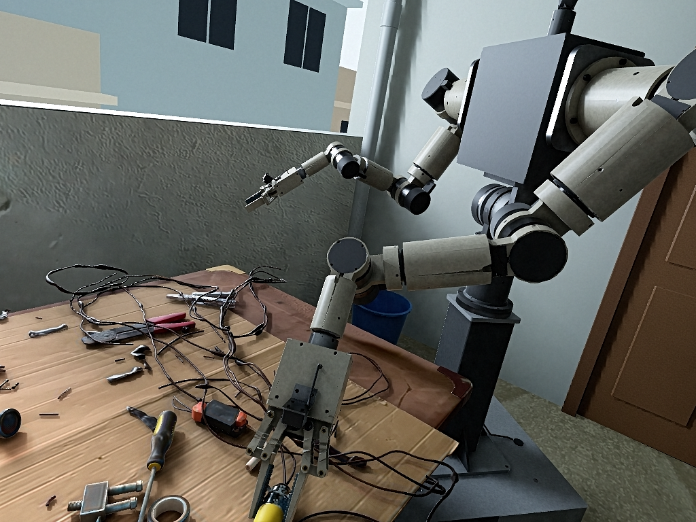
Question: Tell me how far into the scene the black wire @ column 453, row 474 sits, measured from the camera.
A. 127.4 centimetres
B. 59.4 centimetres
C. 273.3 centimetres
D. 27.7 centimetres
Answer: B. 59.4 centimetres

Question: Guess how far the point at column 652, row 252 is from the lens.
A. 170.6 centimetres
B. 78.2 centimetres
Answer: A. 170.6 centimetres

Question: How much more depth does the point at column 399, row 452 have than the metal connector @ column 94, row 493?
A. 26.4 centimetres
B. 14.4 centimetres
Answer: B. 14.4 centimetres

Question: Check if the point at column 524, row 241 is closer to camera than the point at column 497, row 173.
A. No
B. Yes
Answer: B. Yes

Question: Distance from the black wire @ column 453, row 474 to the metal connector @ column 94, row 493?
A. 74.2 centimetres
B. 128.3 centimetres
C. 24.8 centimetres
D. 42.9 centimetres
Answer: D. 42.9 centimetres

